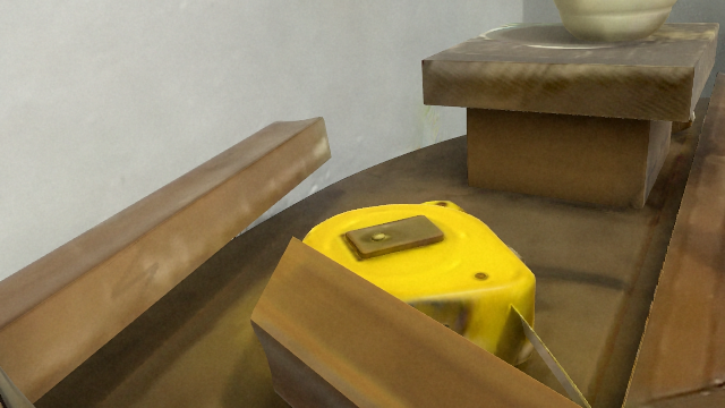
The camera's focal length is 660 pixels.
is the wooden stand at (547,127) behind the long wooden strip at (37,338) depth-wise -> Yes.
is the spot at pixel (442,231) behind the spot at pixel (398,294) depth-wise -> Yes.
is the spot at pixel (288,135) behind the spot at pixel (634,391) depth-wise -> Yes.
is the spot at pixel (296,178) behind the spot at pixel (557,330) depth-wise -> Yes.
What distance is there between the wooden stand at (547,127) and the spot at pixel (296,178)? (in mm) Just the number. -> 169
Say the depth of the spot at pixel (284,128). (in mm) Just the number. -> 387
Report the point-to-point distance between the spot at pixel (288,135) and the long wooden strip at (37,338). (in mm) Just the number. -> 191
